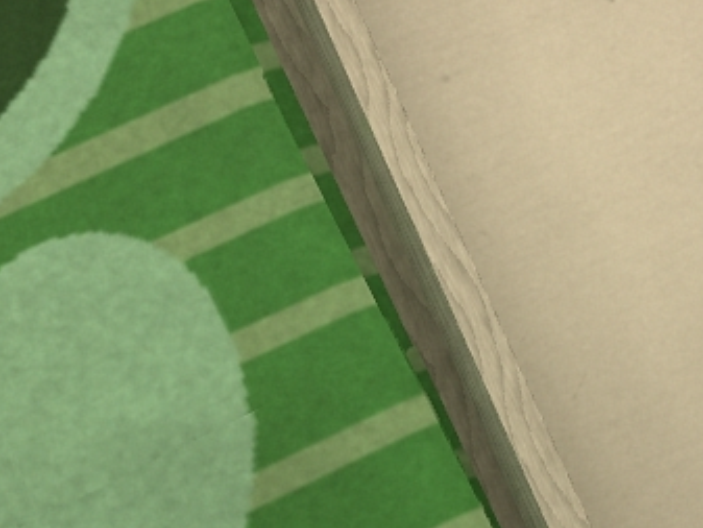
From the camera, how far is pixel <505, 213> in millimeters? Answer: 698mm
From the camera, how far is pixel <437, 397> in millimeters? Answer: 673mm
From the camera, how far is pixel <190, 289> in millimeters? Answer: 667mm
